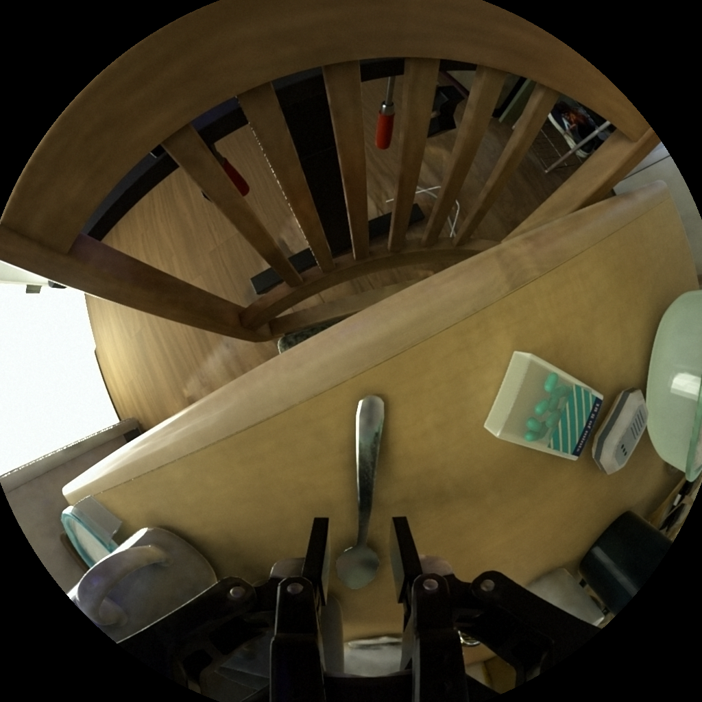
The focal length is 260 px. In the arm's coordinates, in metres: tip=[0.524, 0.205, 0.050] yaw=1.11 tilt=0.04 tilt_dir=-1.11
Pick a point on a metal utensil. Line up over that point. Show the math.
Metal utensil: at (362, 564)
Spot straight below the gripper: (359, 518)
Gap right in the image ≈ 0.003 m
Gap up in the image ≈ -0.053 m
Image right, in the arm's axes = (cos(yaw), sin(yaw)) = (cos(1.11), sin(1.11)) = (0.445, 0.896)
Image up, in the arm's axes = (-sin(yaw), cos(yaw)) = (-0.896, 0.445)
Move = gap right * image right + gap up * image up = 0.003 * (0.445, 0.896) + (-0.053) * (-0.896, 0.445) = (0.049, -0.021) m
New position = tip + move = (0.524, 0.205) + (0.049, -0.021) = (0.573, 0.184) m
Distance to move = sqrt(0.049^2 + (-0.021)^2) = 0.053 m
Lined up already (within 0.02 m)? 0.053 >= 0.02, so no
